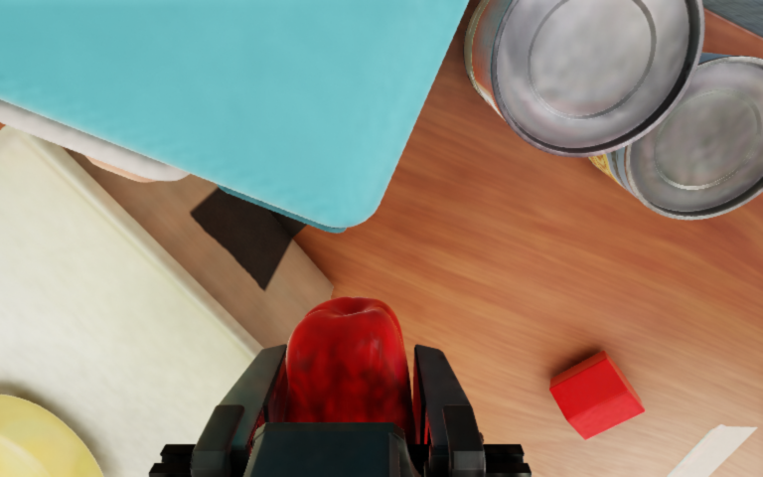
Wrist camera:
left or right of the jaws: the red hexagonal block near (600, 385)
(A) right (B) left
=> (A) right
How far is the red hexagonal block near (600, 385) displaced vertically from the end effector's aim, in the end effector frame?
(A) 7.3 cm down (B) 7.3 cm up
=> (A) 7.3 cm down
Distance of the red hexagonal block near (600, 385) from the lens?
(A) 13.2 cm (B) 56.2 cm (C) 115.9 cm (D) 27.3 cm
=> (D) 27.3 cm
